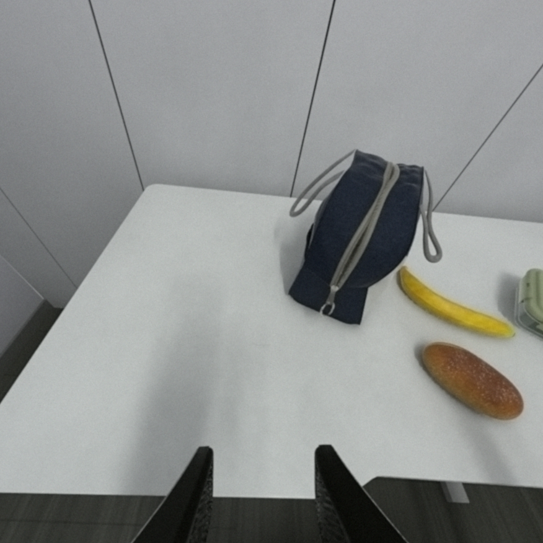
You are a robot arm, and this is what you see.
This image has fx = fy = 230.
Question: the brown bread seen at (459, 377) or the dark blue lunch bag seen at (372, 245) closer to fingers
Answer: The dark blue lunch bag

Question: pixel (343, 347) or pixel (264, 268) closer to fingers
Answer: Pixel (343, 347)

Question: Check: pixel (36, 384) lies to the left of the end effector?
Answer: Yep

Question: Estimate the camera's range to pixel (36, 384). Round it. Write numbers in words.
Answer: Twelve inches

